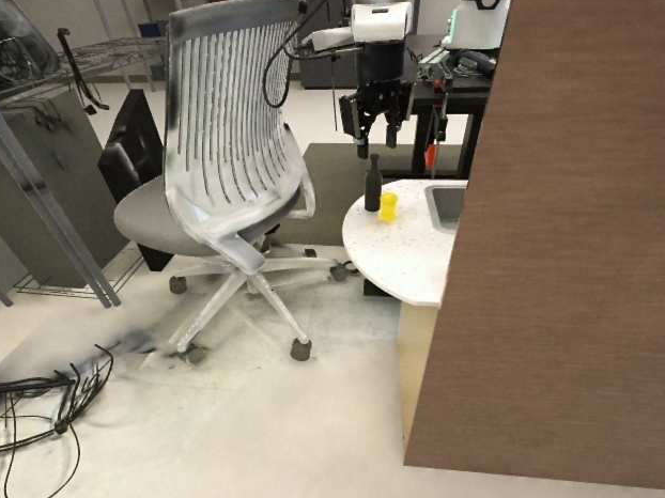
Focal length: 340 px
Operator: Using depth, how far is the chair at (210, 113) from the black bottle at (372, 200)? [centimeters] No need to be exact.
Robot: 37 cm.
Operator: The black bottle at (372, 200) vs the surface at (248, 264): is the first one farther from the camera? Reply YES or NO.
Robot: NO.
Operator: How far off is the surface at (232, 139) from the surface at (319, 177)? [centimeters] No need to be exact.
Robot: 135 cm.
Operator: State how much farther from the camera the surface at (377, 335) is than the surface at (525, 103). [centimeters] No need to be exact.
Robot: 82 cm.
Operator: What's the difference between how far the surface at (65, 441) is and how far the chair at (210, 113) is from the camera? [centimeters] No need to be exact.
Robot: 19 cm.
